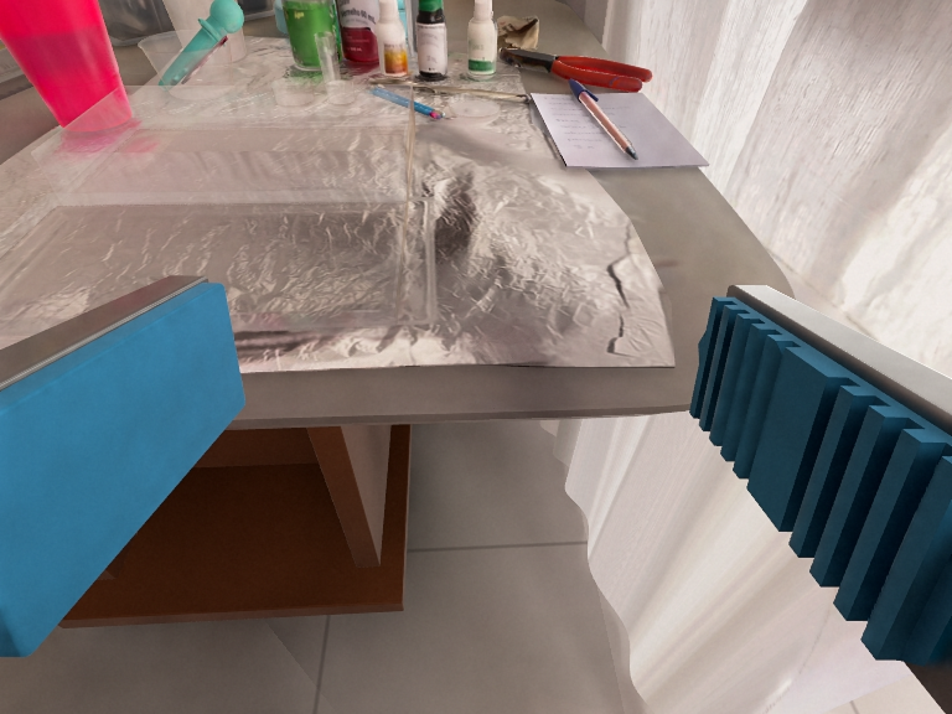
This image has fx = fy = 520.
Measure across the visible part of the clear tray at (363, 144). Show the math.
True size ~ 20.6 cm
Edge pixels: (54, 134), (415, 142)
Apparent size = sqrt((415 - 54)**2 + (142 - 134)**2) = 361 px
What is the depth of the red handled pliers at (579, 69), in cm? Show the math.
True size ~ 13.9 cm
Edge pixels: (499, 56), (649, 81)
Apparent size = sqrt((649 - 499)**2 + (81 - 56)**2) = 152 px
Depth = focal length * true size / apparent size = 520 * 13.9 / 152 = 47.6 cm
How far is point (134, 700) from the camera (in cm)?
76.6
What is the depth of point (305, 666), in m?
0.801
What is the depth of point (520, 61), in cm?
47.1
